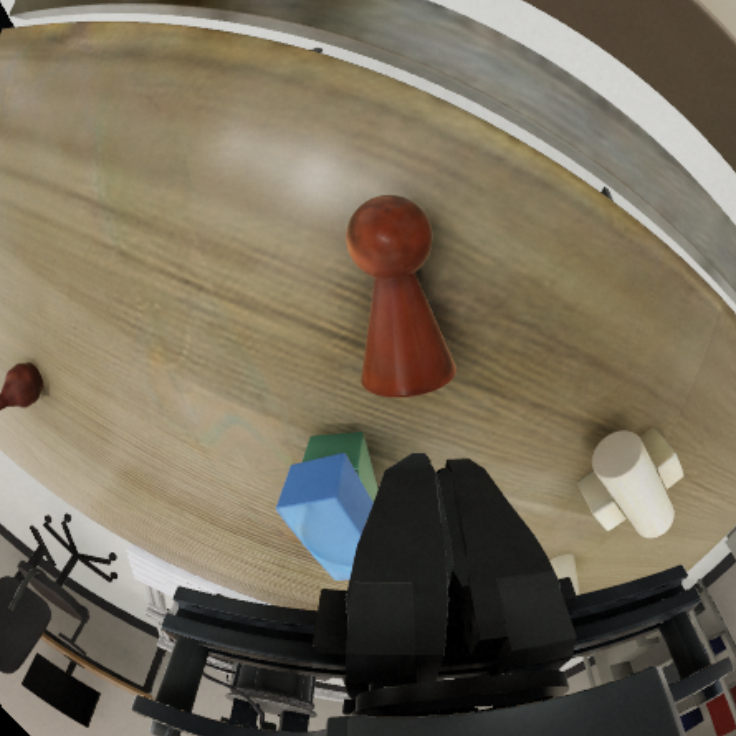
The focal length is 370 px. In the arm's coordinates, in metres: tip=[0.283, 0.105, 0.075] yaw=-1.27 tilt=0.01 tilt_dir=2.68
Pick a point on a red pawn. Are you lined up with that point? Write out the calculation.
Red pawn: at (389, 257)
Spot straight below the gripper: (422, 386)
Error right in the picture ≈ -0.012 m
Error up in the picture ≈ 0.046 m
Picture right, in the arm's axes = (cos(yaw), sin(yaw)) = (cos(-1.27), sin(-1.27)) = (0.296, -0.955)
Picture up, in the arm's axes = (-sin(yaw), cos(yaw)) = (0.955, 0.296)
Move = error right * picture right + error up * picture up = -0.012 * (0.296, -0.955) + 0.046 * (0.955, 0.296) = (0.040, 0.025) m
Target = tip + move = (0.283, 0.105) + (0.040, 0.025) = (0.323, 0.130) m
Distance to move = sqrt(0.040^2 + 0.025^2) = 0.047 m
Lined up (within 0.02 m)? 0.047 >= 0.02, so no
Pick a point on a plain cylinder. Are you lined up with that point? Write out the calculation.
Plain cylinder: at (612, 462)
Spot straight below the gripper: (422, 386)
Error right in the picture ≈ 0.099 m
Error up in the picture ≈ -0.051 m
Picture right, in the arm's axes = (cos(yaw), sin(yaw)) = (cos(-1.27), sin(-1.27)) = (0.296, -0.955)
Picture up, in the arm's axes = (-sin(yaw), cos(yaw)) = (0.955, 0.296)
Move = error right * picture right + error up * picture up = 0.099 * (0.296, -0.955) + (-0.051) * (0.955, 0.296) = (-0.019, -0.110) m
Target = tip + move = (0.283, 0.105) + (-0.019, -0.110) = (0.264, -0.005) m
Distance to move = sqrt((-0.019)^2 + (-0.110)^2) = 0.112 m
Lined up (within 0.02 m)? 0.112 >= 0.02, so no
